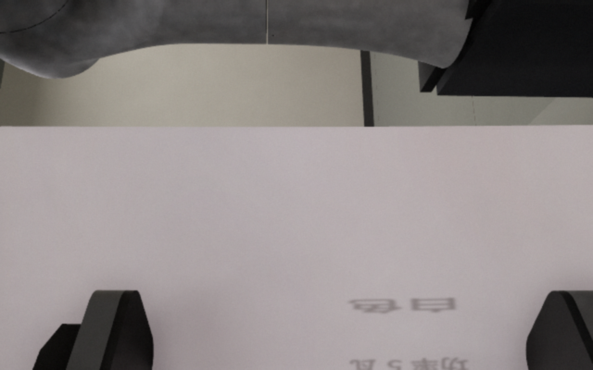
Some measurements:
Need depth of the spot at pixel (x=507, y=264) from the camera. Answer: 12.0 centimeters from the camera.
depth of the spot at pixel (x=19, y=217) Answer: It's about 11.9 centimeters away.
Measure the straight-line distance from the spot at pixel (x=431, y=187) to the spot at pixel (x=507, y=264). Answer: Just about 2.3 centimeters.
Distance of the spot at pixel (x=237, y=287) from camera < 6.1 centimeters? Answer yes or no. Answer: No
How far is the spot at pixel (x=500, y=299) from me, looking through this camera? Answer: Its depth is about 11.8 centimeters.
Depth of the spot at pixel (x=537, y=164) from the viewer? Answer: Its depth is about 12.8 centimeters.
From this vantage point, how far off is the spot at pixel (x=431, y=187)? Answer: It's about 12.5 centimeters away.
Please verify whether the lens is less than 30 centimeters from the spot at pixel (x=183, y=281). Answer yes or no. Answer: Yes
